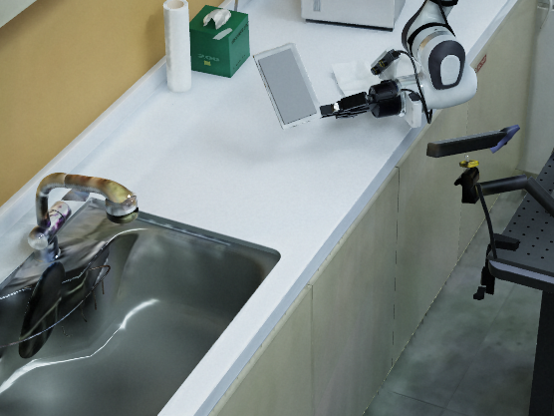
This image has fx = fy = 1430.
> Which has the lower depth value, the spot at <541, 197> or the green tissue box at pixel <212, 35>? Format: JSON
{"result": "spot at <541, 197>"}
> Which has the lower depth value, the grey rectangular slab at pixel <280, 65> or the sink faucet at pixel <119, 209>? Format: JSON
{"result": "sink faucet"}
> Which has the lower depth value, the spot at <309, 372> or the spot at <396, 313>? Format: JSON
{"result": "spot at <309, 372>"}
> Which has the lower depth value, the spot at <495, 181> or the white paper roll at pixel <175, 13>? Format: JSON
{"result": "spot at <495, 181>"}
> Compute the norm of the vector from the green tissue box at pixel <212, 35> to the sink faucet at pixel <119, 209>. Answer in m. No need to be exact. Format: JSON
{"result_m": 0.9}
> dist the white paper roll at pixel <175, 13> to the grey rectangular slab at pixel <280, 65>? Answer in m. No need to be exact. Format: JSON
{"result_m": 0.3}
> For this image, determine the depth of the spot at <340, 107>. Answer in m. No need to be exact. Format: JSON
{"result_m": 3.1}
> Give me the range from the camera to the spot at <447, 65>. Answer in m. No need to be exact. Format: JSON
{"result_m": 3.1}
